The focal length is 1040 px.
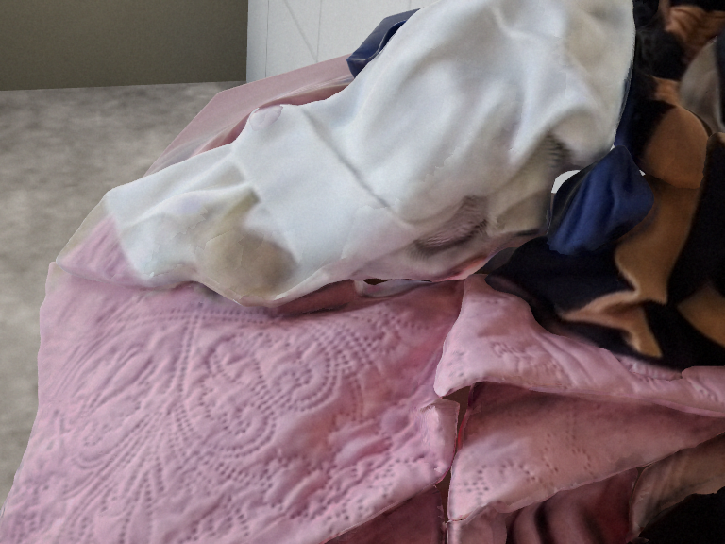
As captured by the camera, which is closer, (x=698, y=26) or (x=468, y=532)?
(x=468, y=532)

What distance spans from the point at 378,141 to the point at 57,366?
21.0cm

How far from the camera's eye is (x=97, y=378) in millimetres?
522

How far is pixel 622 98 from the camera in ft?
1.450

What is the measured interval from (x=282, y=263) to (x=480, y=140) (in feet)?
0.364

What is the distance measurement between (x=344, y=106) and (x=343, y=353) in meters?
0.157

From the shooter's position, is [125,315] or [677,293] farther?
[125,315]

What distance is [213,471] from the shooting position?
1.469 ft

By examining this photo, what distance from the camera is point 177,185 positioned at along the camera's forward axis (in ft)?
1.836

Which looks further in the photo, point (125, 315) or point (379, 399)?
point (125, 315)

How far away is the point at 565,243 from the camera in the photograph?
0.449 meters

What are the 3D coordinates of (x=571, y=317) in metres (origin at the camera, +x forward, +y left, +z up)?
(0.460, -0.092, -0.020)

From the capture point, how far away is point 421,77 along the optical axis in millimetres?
465

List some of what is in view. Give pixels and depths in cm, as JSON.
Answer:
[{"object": "blue garment", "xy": [621, 205], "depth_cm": 43.1}, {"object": "white cloth", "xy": [466, 161], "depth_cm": 44.8}]

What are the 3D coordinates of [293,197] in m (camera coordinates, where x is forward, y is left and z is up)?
(0.497, 0.033, 0.035)

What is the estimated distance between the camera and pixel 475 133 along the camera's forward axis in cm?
44.7

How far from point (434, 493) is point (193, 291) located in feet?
0.553

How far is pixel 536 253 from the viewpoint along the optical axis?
0.461 meters
